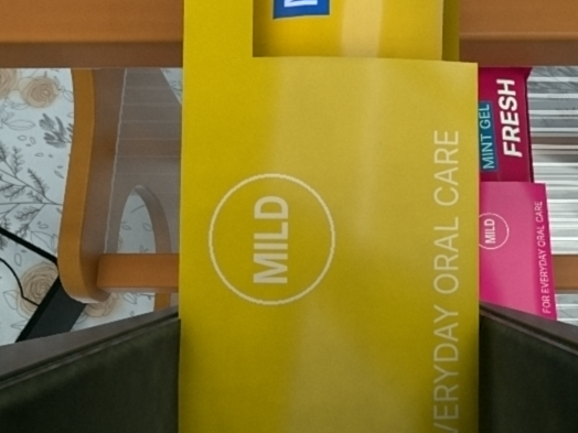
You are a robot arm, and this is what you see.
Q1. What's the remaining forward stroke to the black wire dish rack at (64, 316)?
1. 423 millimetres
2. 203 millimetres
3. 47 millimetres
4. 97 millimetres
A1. 2.

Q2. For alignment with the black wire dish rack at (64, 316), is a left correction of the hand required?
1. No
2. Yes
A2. 2.

